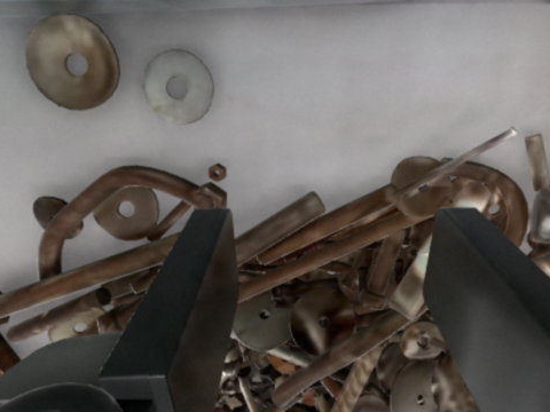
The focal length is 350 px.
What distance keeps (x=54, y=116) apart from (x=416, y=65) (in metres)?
0.14

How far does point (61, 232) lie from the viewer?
15.0 cm

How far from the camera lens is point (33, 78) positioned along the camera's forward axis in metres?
0.14

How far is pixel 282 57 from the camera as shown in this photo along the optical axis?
0.453 ft

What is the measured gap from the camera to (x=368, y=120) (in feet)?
0.47

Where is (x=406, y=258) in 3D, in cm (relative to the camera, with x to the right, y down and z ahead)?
(5.9, 2.3, 15.4)

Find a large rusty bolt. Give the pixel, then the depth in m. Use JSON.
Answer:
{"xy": [86, 277], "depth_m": 0.146}

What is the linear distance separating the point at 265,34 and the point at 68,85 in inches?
3.08

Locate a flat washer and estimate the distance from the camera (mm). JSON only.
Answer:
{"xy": [196, 71], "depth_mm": 138}

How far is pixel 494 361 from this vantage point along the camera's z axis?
47 mm

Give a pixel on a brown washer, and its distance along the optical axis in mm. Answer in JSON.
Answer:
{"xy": [102, 72], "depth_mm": 139}

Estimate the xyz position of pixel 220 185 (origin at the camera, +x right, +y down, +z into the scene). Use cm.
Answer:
(-2.3, -0.9, 15.2)

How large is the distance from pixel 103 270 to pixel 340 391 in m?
0.11

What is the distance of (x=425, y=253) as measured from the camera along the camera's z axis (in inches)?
5.22

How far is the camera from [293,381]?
0.469ft

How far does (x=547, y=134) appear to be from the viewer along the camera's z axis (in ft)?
0.46

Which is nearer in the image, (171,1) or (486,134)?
(171,1)

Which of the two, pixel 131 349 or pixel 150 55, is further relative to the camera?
pixel 150 55

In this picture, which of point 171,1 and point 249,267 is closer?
point 171,1

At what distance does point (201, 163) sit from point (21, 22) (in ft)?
0.27
